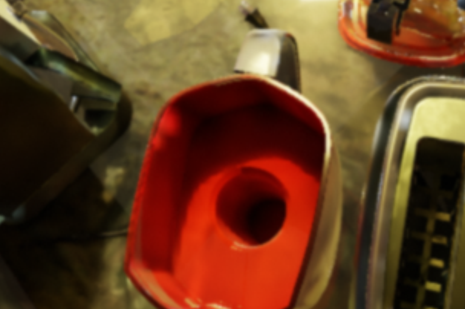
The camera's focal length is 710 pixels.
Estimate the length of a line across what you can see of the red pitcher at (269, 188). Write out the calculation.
Physical size ~ 16.3 cm
Opposite edges: (140, 170), (342, 199)
Size in pixels = sqrt((342 - 140)**2 + (199 - 170)**2) = 204 px
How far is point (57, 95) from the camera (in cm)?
69.5
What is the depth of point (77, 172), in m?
0.84
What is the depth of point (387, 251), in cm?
54.5
